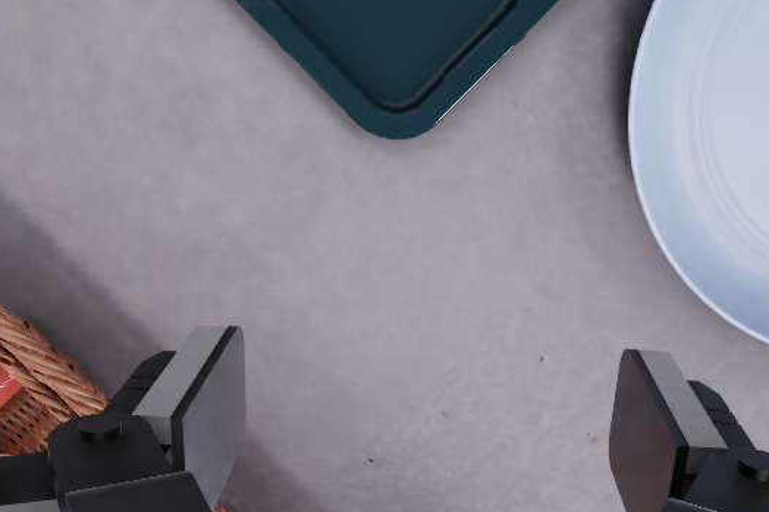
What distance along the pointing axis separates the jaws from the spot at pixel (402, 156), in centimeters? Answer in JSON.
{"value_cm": 24.2}
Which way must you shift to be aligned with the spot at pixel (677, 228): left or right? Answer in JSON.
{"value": "right"}
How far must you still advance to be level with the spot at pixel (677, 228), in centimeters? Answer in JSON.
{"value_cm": 21.2}
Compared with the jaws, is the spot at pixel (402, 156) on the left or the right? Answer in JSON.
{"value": "left"}
